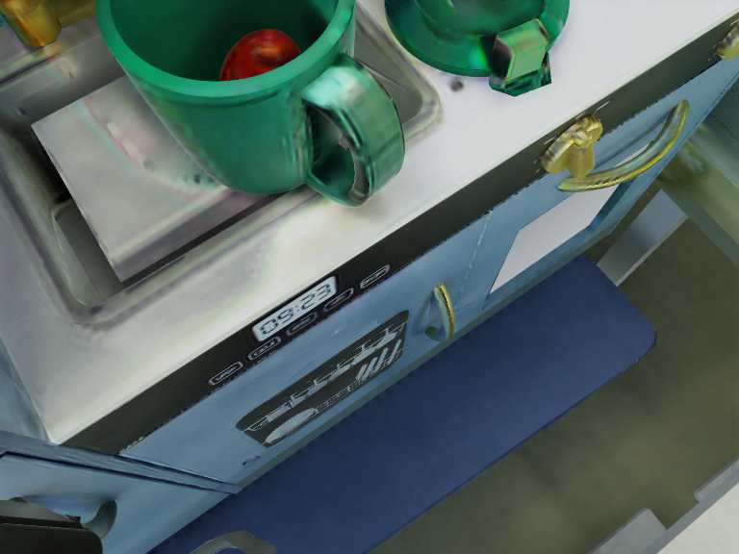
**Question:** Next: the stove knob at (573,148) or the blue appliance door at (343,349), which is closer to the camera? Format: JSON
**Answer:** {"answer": "stove knob"}

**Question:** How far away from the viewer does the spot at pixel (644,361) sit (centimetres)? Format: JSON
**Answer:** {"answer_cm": 120.3}

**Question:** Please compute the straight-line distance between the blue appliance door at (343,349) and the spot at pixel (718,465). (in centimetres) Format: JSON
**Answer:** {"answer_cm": 98.5}

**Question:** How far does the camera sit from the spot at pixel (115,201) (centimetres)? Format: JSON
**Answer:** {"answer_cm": 32.3}

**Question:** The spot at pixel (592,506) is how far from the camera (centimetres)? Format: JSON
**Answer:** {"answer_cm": 111.0}

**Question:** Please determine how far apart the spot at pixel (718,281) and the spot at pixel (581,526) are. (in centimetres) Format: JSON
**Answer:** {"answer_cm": 56.0}

